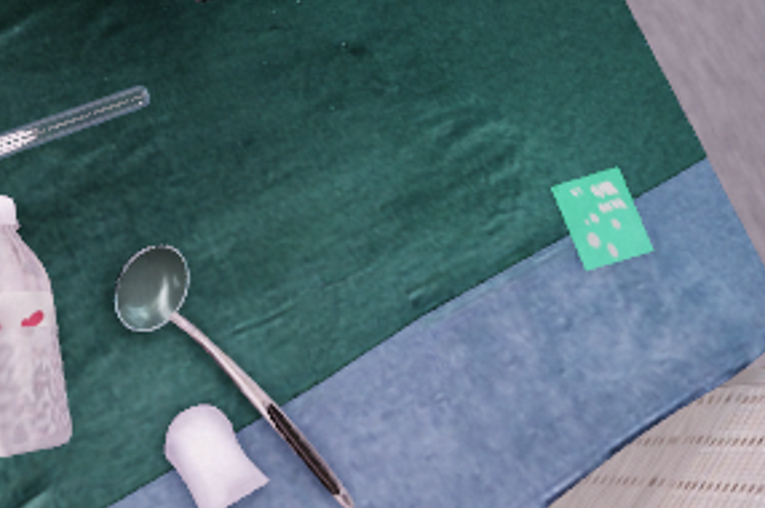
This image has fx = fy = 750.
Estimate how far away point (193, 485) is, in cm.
62.0
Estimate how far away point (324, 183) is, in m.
0.724
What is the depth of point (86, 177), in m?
0.649
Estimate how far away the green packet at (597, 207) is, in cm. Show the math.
Real size ≈ 10.1 cm
Edges: (584, 176), (620, 261)
Apparent size = √((620 − 584)² + (261 − 176)²) = 92 px
Distance from the camera = focal length × real size / apparent size = 750 × 10.1 / 92 = 82.3 cm
